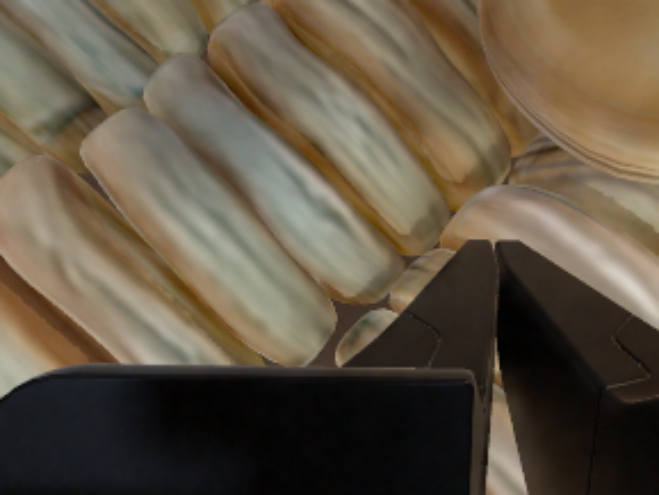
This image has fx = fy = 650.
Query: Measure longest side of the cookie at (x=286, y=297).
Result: 3 inches.
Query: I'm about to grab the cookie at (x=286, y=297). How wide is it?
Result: 1 inch.
